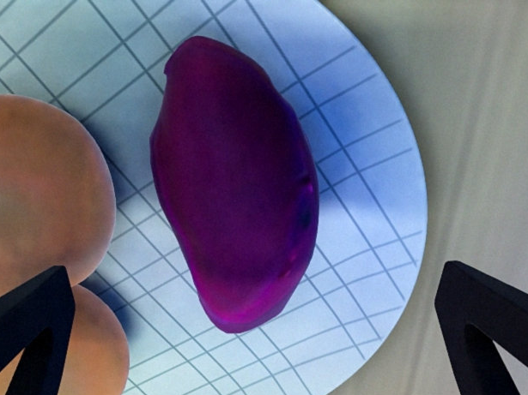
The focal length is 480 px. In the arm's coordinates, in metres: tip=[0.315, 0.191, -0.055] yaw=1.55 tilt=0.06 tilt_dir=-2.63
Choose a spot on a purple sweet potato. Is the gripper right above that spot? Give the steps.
Purple sweet potato: at (259, 206)
Spot straight below the gripper: (251, 212)
Error right in the picture ≈ 0.002 m
Error up in the picture ≈ 0.002 m
Picture right, in the arm's axes = (cos(yaw), sin(yaw)) = (cos(1.55), sin(1.55)) = (0.021, 1.000)
Picture up, in the arm's axes = (-sin(yaw), cos(yaw)) = (-1.000, 0.021)
Move = error right × picture right + error up × picture up = 0.002 × (0.021, 1.000) + 0.002 × (-1.000, 0.021) = (-0.002, 0.002) m
New position = tip + move = (0.315, 0.191) + (-0.002, 0.002) = (0.313, 0.193) m
Length of the move = √((-0.002)² + 0.002²) = 0.003 m
Lined up (within 0.02 m)? 0.003 < 0.02, so yes
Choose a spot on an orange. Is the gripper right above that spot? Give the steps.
Orange: at (48, 203)
Spot straight below the gripper: (251, 212)
Error right in the picture ≈ -0.063 m
Error up in the picture ≈ 0.005 m
Picture right, in the arm's axes = (cos(yaw), sin(yaw)) = (cos(1.55), sin(1.55)) = (0.021, 1.000)
Picture up, in the arm's axes = (-sin(yaw), cos(yaw)) = (-1.000, 0.021)
Move = error right × picture right + error up × picture up = -0.063 × (0.021, 1.000) + 0.005 × (-1.000, 0.021) = (-0.006, -0.063) m
New position = tip + move = (0.315, 0.191) + (-0.006, -0.063) = (0.309, 0.128) m
Length of the move = √((-0.006)² + (-0.063)²) = 0.063 m
Lined up (within 0.02 m)? 0.063 ≥ 0.02, so no
